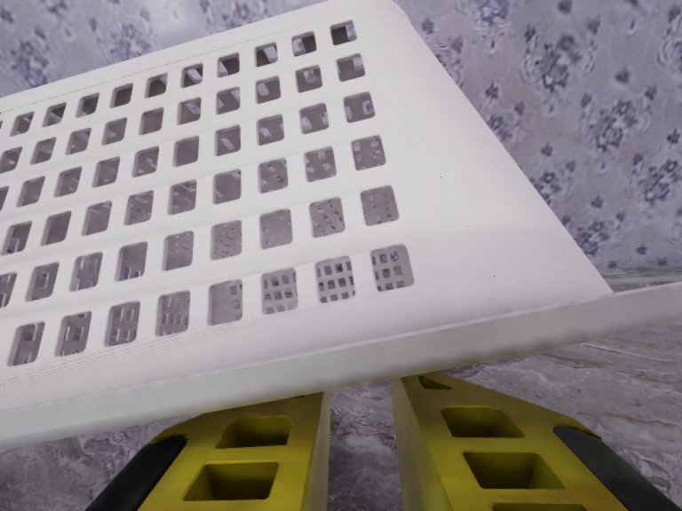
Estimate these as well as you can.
At what distance from the camera does the white plastic basket at (455, 181) appear in meters? Answer in a sentence.
The white plastic basket at (455, 181) has a depth from the camera of 0.08 m.

Of the two, the spot at pixel (174, 438) and the spot at pixel (385, 478), which one is farther back? Answer in a sentence.
In this photo, of the spot at pixel (174, 438) and the spot at pixel (385, 478), the more distant one is the spot at pixel (385, 478).

How far into the scene is the spot at pixel (514, 150), counting from the camera in meters? Answer in a sentence.
The scene depth at the spot at pixel (514, 150) is 0.43 m.

What's the distance between the spot at pixel (514, 150) and the white plastic basket at (455, 181) in meters? Answer in a sentence.
As the crow flies, the spot at pixel (514, 150) to the white plastic basket at (455, 181) is 0.39 m.

